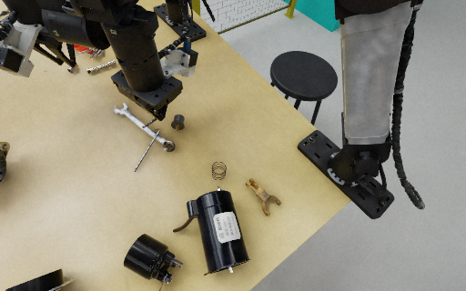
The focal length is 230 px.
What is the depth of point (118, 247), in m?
0.36
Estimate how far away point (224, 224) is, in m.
0.33
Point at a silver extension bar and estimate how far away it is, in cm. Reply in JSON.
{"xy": [101, 67], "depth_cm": 55.1}
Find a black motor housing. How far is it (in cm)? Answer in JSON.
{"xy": [224, 231], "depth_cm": 32.4}
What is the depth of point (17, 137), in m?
0.44
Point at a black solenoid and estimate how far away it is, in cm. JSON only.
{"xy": [156, 266], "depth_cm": 31.0}
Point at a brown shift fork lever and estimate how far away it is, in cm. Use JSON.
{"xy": [264, 195], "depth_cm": 40.8}
